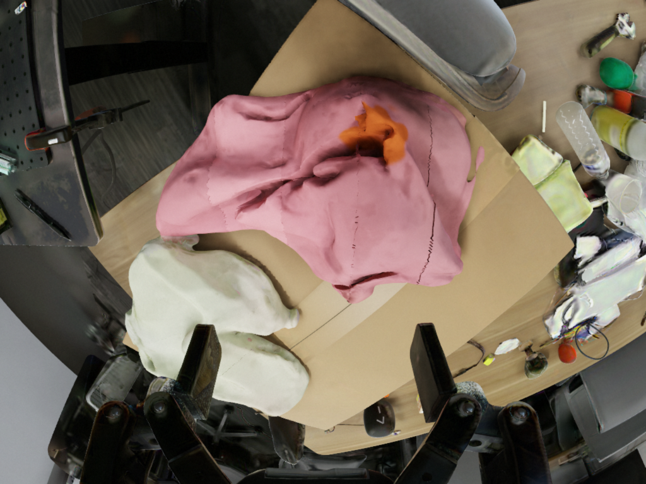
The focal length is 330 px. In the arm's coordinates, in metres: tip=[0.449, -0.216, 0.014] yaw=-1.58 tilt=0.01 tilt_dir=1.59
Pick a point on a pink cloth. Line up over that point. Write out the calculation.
Pink cloth: pixel (403, 179)
Spot straight below the gripper: (319, 219)
Offset right in the image ≈ 0.050 m
Offset up in the image ≈ 0.038 m
Image right, in the arm's axes = (cos(yaw), sin(yaw)) = (cos(-1.58), sin(-1.58)) = (-0.009, -1.000)
Image up, in the arm's axes = (-sin(yaw), cos(yaw)) = (1.000, -0.009)
Move = offset right × image right + offset up × image up = 0.050 × (-0.009, -1.000) + 0.038 × (1.000, -0.009) = (0.038, -0.050) m
Goal = tip + move = (0.449, -0.216) + (0.038, -0.050) = (0.487, -0.266) m
Distance to move = √(0.038² + (-0.050)²) = 0.063 m
Lined up before the move (within 0.02 m)? 0.063 ≥ 0.02, so no
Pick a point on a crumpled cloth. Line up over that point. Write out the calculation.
Crumpled cloth: pixel (183, 299)
Spot straight below the gripper: (319, 219)
Offset right in the image ≈ -0.122 m
Offset up in the image ≈ -0.083 m
Image right, in the arm's axes = (cos(yaw), sin(yaw)) = (cos(-1.58), sin(-1.58)) = (-0.009, -1.000)
Image up, in the arm's axes = (-sin(yaw), cos(yaw)) = (1.000, -0.009)
Move = offset right × image right + offset up × image up = -0.122 × (-0.009, -1.000) + (-0.083) × (1.000, -0.009) = (-0.082, 0.123) m
Goal = tip + move = (0.449, -0.216) + (-0.082, 0.123) = (0.367, -0.093) m
Distance to move = √((-0.082)² + 0.123²) = 0.148 m
Lined up before the move (within 0.02 m)? 0.148 ≥ 0.02, so no
